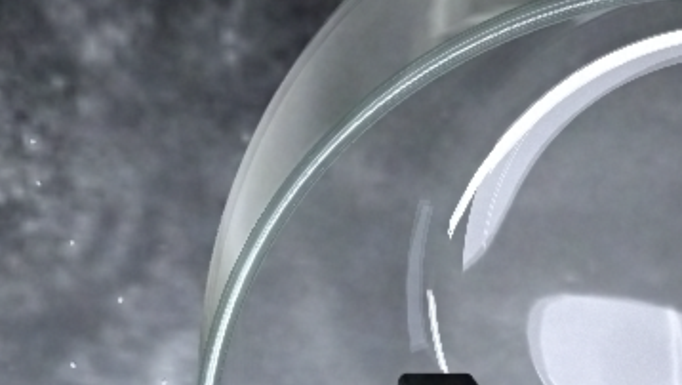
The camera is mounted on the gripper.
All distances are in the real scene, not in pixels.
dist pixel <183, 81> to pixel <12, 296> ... 5.1 centimeters
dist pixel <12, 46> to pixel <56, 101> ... 1.2 centimeters
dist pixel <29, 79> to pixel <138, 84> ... 2.0 centimeters
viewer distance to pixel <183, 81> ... 22.3 centimeters
